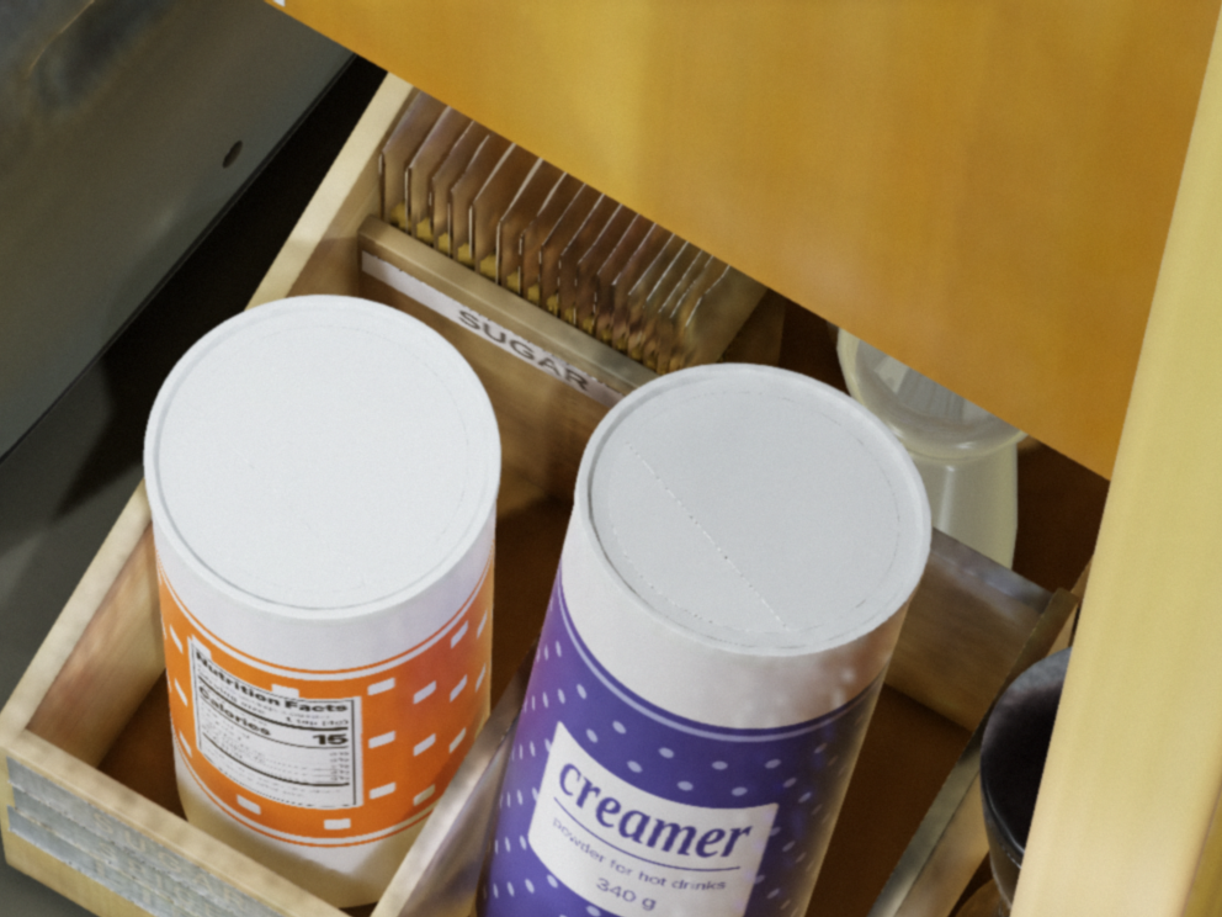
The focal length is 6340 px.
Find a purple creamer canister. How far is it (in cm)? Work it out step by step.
Position in the image: (655, 634)
Endpoints: (533, 664), (852, 775)
Size in the image = √((852 − 533)² + (775 − 664)²) = 338 px
Actual size ≈ 7.5 cm
Depth = focal length × actual size / size in the image = 6340 × 7.5 / 338 = 140.7 cm
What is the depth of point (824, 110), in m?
1.02
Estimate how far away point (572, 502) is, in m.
1.56
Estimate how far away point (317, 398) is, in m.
1.38
